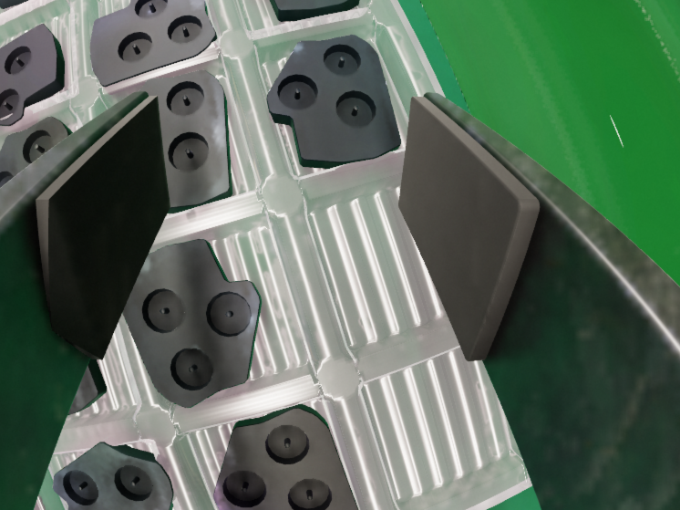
How far left or right, up or down, and forward or back must the fingertips move to reach pixel (x=118, y=55) (cm)? 6.1 centimeters left, 1.7 centimeters up, 5.9 centimeters forward
Relative to the TCP, is the black housing located at (x=326, y=127) off to the right? (Y/N) Y
Is the black housing located at (x=326, y=127) still farther away than 10 centimeters along the line the tool tip is pointing? (Y/N) N
